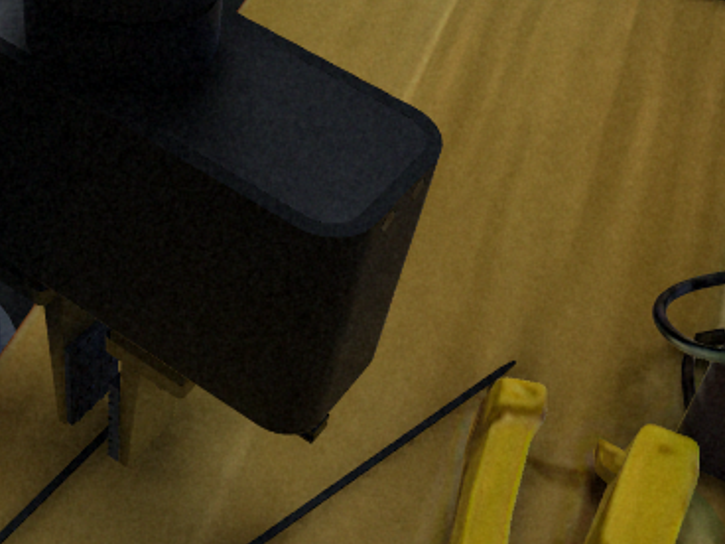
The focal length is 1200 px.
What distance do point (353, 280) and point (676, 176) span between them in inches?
11.79

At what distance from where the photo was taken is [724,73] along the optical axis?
0.563 m

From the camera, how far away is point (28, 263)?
29.8 centimetres

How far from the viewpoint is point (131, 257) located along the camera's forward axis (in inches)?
10.61

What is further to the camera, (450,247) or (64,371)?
(450,247)

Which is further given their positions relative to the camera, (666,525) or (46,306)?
(666,525)

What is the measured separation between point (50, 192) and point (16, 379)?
0.436 ft

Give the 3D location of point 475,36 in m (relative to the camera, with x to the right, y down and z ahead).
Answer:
(0.052, -0.108, 0.551)

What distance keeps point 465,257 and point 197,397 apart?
12.2 cm

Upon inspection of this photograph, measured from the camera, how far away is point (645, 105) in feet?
1.764

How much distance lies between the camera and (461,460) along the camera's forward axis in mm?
395

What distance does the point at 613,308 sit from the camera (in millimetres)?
452

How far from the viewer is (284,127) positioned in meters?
0.247

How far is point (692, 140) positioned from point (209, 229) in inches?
13.13

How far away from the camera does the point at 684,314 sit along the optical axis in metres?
0.456

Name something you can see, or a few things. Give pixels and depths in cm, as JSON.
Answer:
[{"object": "black zip tie", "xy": [28, 511], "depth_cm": 35.3}]

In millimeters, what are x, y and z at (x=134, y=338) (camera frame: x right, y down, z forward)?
(-56, 16, 291)

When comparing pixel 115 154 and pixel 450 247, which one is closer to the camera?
pixel 115 154
